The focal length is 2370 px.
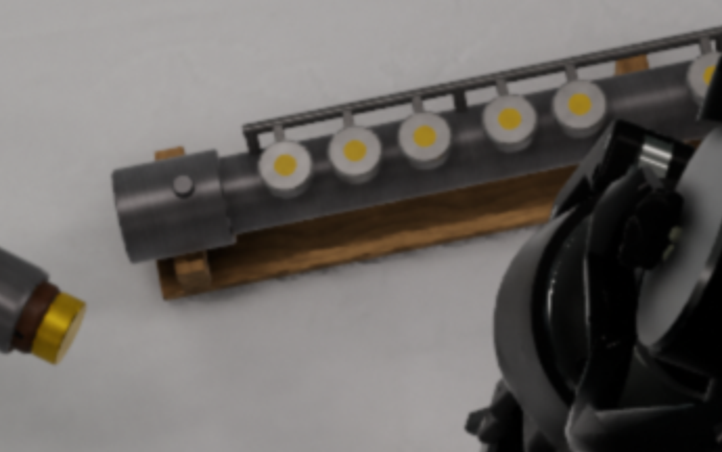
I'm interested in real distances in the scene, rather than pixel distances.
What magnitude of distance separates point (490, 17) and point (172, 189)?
16.8cm

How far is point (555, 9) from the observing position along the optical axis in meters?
1.011

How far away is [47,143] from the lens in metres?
1.005

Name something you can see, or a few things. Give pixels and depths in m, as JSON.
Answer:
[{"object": "brown hollow cylinder", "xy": [38, 312], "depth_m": 0.788}]

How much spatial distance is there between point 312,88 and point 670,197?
47.1cm

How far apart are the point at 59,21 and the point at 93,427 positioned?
18.1 centimetres

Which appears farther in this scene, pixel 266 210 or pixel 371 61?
pixel 371 61

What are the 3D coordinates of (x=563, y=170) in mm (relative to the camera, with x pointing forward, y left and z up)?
(980, -83, 23)

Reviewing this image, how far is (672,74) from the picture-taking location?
37.21 inches

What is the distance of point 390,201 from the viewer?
953mm

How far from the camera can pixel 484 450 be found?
76.9 centimetres

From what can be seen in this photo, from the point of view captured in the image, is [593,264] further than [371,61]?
No

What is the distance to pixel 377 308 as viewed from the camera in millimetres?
974

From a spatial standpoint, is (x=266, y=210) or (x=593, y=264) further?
(x=266, y=210)

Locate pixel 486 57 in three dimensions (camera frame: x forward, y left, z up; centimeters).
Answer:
(100.6, -5.3, 7.1)

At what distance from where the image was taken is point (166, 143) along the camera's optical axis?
1.002 meters

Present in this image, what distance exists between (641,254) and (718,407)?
2.29 inches

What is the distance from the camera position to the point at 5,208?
0.997 metres
